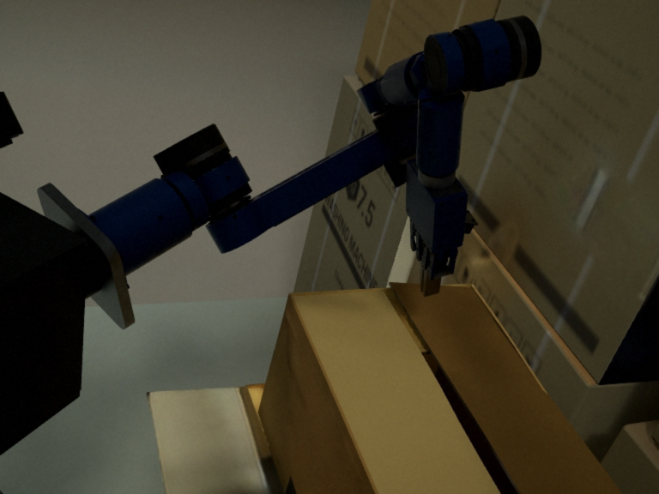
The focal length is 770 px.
In the actual world, the spot at (613, 329) is how far from the spot at (583, 99)? [meters] Reply in plain English.
The distance from the spot at (613, 329) to the spot at (583, 99) is 0.36 metres.
How far does the spot at (583, 99) lie from the point of view of this shot? [meters] Reply in plain English.
The z-distance from the camera to the spot at (583, 99) is 1.20 metres.
The spot at (577, 289) further away than the spot at (340, 287)? Answer yes or no.
No.
Is the spot at (365, 45) or the spot at (571, 3) the nearer one? Reply in plain English.
Of the spot at (571, 3) and the spot at (365, 45), the one nearer the lens is the spot at (571, 3).
What's the distance from my viewpoint to the spot at (613, 329)? [meters] Reply in plain English.
The spot at (613, 329) is at a depth of 1.14 metres.
Measure the straight-line distance from the spot at (365, 45) to the spot at (577, 289). [meters] Reply in plain English.
Measured in 3D, the distance from the spot at (365, 45) to the spot at (577, 289) is 1.06 metres.
